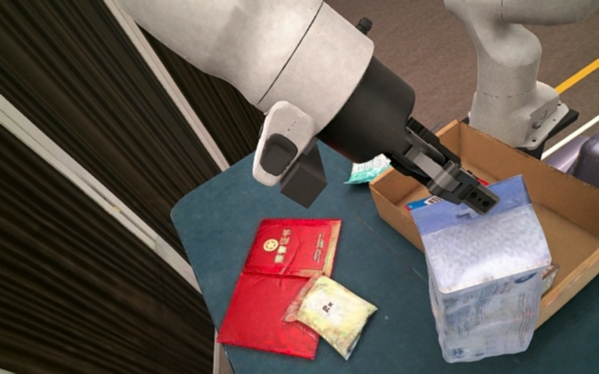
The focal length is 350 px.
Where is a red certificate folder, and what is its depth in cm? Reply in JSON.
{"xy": [271, 285], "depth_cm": 79.1}
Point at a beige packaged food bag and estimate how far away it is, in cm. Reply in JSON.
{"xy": [322, 306], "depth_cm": 69.4}
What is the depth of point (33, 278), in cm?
79.2
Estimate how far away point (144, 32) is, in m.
1.330
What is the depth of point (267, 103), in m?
0.245
